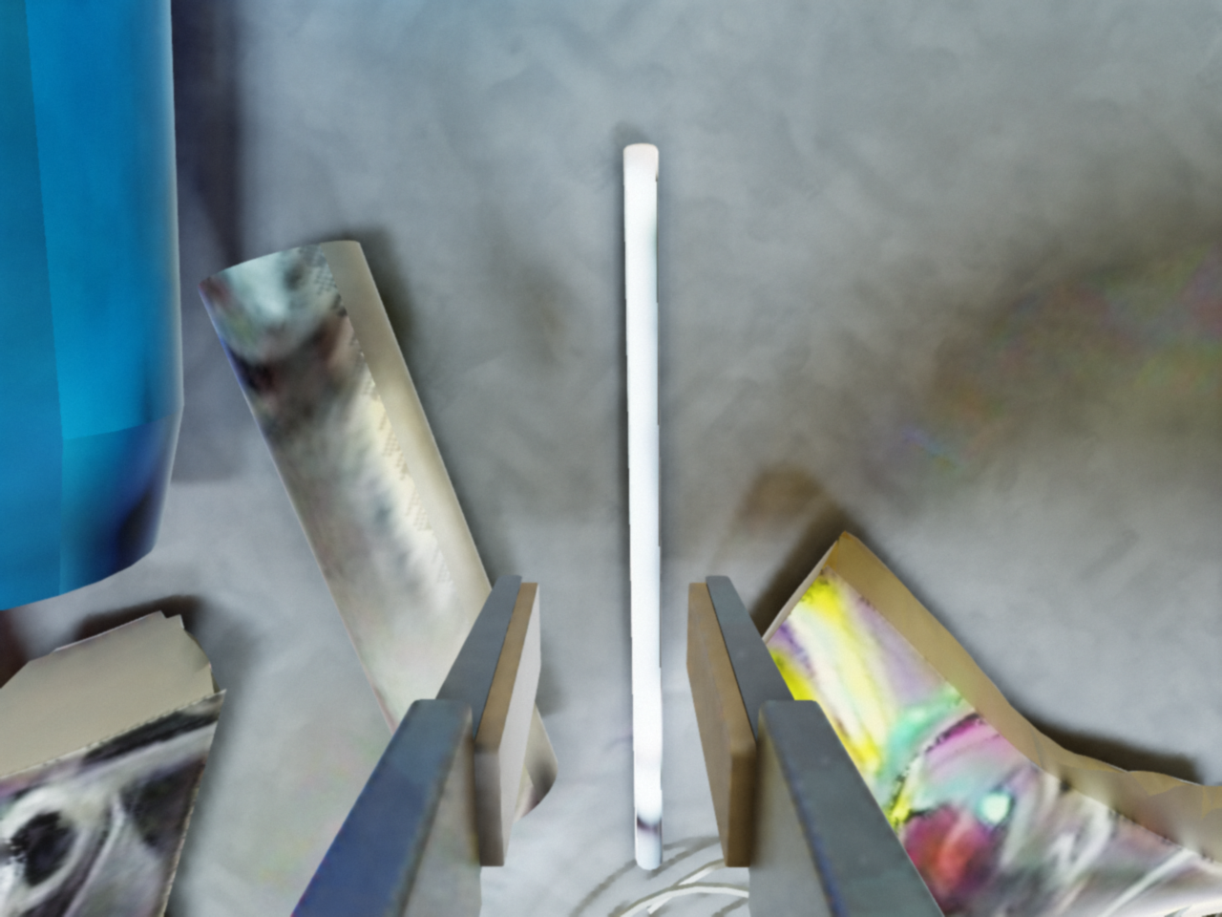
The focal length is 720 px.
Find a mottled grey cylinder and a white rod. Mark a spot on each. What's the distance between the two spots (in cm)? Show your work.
Mottled grey cylinder: pixel (415, 548), depth ~ 15.5 cm
White rod: pixel (642, 220), depth ~ 16.9 cm
Offset across the image ~ 8.9 cm
Depth offset = 16.9 - 15.5 = 1.4 cm
Total distance = sqrt(offset across the image**2 + depth offset**2) = sqrt(8.9**2 + 1.4**2) = 9.0 cm
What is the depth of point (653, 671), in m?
0.194
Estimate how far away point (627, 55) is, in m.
0.169
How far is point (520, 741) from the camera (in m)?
0.105
